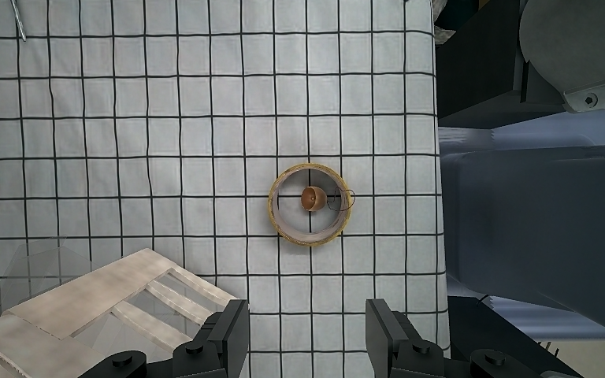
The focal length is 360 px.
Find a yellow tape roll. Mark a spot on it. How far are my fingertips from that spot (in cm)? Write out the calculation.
Where the fingertips would meet: at (306, 326), depth ≈ 14.5 cm
Yellow tape roll: at (309, 239), depth ≈ 38.8 cm
Forward = object depth - fingertip depth = 38.8 - 14.5 = 24.3 cm
Right of the fingertips ≈ 0.5 cm
Down from the fingertips ≈ 0.0 cm
Distance = sqrt(forward^2 + right^2 + down^2) = sqrt(24.3^2 + 0.5^2 + 0.0^2) = 24.3 cm
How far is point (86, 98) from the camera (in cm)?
43.0
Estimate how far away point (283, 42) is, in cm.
42.4
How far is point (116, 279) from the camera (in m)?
0.337
